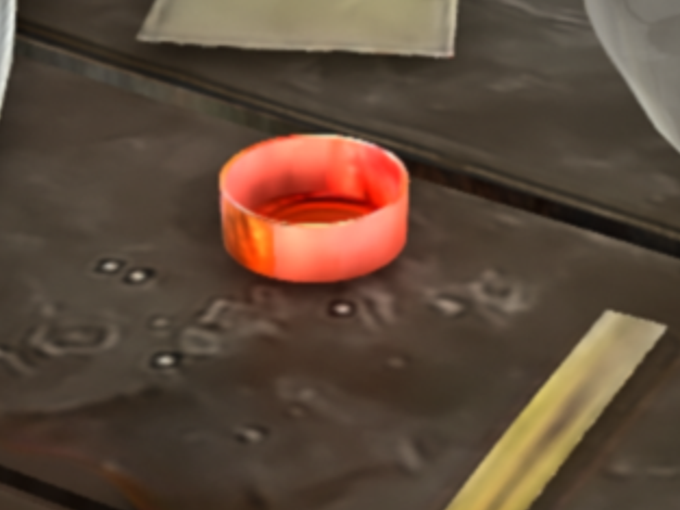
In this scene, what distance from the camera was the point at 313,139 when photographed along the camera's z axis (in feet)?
1.775

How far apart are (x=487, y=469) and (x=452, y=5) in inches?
5.55

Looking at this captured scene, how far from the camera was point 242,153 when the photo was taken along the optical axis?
537 millimetres

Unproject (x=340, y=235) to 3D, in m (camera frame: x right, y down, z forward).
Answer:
(0.000, -0.003, 0.518)

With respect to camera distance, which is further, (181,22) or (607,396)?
(181,22)

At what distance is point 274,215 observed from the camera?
53.9cm

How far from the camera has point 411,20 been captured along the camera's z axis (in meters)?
0.592

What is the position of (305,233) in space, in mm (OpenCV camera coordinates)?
(-5, -3, 517)

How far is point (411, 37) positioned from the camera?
0.588 meters

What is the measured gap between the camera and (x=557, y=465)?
1.564 feet

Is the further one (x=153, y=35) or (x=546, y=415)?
(x=153, y=35)

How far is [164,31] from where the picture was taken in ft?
1.941

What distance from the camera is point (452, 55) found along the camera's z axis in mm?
584

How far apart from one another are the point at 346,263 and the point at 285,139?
0.030 m

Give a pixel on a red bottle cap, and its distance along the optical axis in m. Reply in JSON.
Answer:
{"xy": [294, 183], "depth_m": 0.545}

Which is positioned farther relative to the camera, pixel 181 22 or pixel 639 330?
pixel 181 22

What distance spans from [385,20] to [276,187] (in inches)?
2.37

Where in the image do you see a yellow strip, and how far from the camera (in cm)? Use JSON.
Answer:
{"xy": [561, 409], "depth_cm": 48.9}
